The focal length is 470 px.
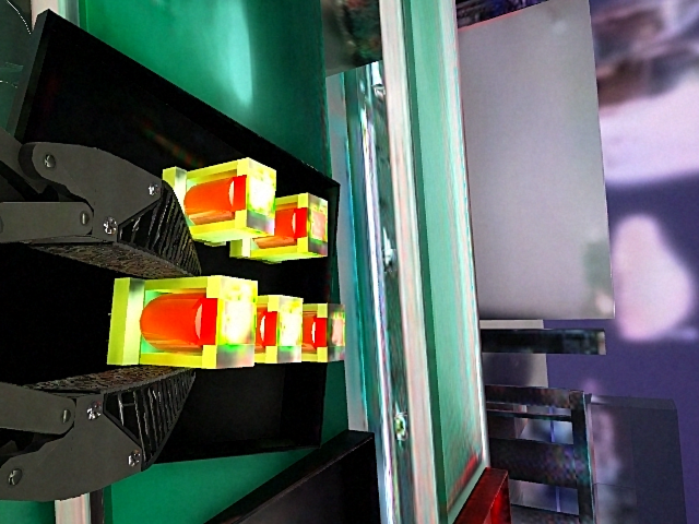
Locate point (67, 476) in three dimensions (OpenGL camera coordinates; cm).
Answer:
(-6.5, -5.0, -11.0)

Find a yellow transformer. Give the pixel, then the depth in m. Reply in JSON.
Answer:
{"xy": [177, 318], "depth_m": 0.166}

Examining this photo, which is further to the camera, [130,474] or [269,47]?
[269,47]

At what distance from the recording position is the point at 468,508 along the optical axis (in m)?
0.493

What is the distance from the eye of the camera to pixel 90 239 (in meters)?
0.125

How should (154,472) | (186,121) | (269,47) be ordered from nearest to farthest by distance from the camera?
(154,472)
(186,121)
(269,47)

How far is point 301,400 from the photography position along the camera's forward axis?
295 millimetres

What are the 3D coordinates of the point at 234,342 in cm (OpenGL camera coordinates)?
(-4.1, -2.9, -16.8)

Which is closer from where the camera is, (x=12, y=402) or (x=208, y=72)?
(x=12, y=402)

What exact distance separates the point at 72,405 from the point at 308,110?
0.292 m

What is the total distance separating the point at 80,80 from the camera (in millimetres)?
199

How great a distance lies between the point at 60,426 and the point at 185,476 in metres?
0.147

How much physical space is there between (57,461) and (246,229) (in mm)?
123

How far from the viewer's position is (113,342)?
6.91 inches

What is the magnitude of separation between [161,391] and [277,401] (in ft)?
0.508

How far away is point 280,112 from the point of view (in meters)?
0.329

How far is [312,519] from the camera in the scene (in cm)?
32.0

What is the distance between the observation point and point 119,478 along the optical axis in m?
0.128
